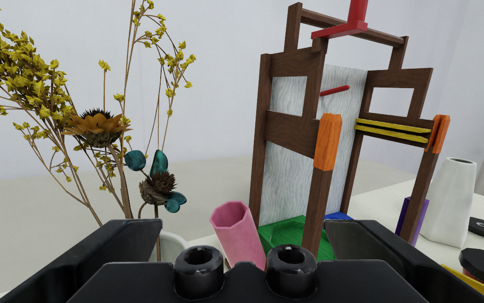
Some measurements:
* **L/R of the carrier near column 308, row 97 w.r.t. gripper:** right
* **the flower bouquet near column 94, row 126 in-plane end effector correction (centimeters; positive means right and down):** [-9, -4]
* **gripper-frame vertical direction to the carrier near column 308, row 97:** up
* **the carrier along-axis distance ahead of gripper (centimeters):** 12
